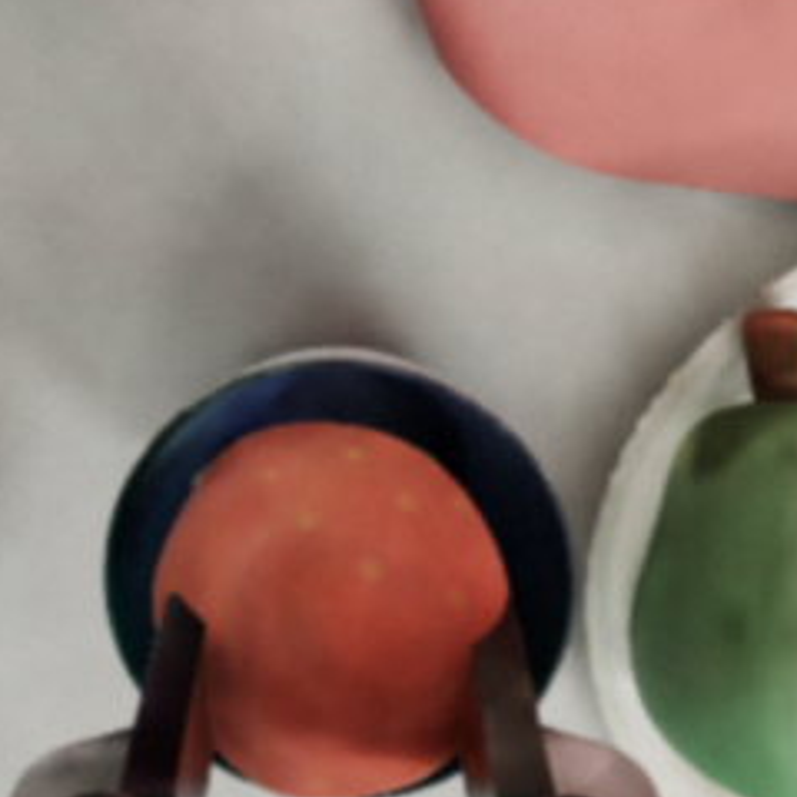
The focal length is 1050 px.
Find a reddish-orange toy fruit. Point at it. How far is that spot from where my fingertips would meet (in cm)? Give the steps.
Where the fingertips would meet: pixel (338, 642), depth ≈ 15.2 cm
Reddish-orange toy fruit: pixel (366, 652), depth ≈ 13.1 cm
Forward = object depth − fingertip depth = 13.1 − 15.2 = -2.1 cm
Right of the fingertips ≈ 0.4 cm
Down from the fingertips ≈ -0.5 cm
Straight-line distance = √(forward² + right² + down²) = √((-2.1)² + 0.4² + (-0.5)²) = 2.2 cm
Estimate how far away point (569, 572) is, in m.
0.171
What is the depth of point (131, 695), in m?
0.261
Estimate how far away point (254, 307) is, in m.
0.247
